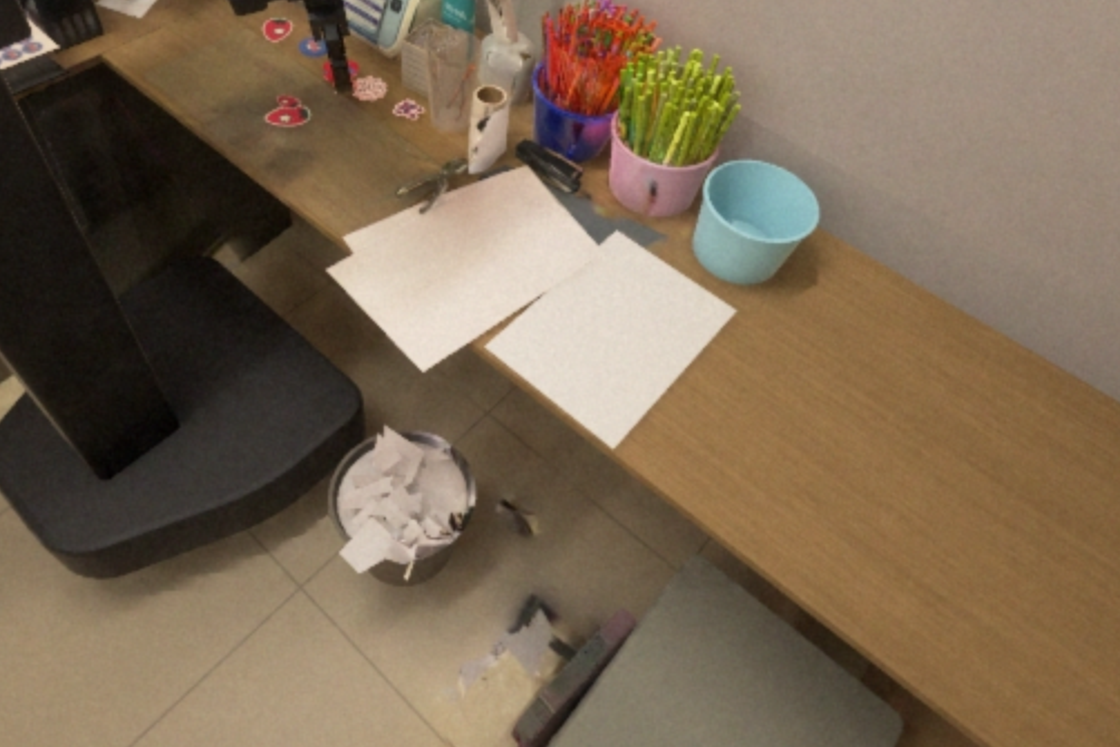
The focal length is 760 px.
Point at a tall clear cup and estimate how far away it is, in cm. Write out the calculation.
Location: (454, 56)
Edges: (452, 29), (452, 133)
Size in pixels = 133 - 29 = 104 px
True size ≈ 15.8 cm
Depth = focal length * true size / size in pixels = 760 * 15.8 / 104 = 115.5 cm
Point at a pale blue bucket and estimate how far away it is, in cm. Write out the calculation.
Location: (761, 206)
Edges: (744, 285), (769, 162)
Size in pixels = sqrt((769 - 744)^2 + (285 - 162)^2) = 126 px
True size ≈ 18.1 cm
Depth = focal length * true size / size in pixels = 760 * 18.1 / 126 = 109.2 cm
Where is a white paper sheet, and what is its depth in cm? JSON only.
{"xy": [449, 304], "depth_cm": 101.6}
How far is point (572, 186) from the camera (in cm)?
116.9
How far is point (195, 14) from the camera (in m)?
1.373
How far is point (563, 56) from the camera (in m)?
1.068
